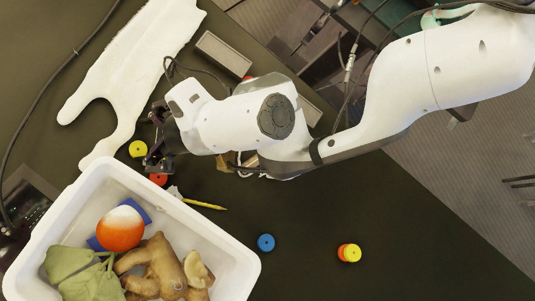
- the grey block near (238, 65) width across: 5.5 cm
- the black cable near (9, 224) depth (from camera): 69.4 cm
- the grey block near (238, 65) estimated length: 12.5 cm
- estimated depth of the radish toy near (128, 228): 68.6 cm
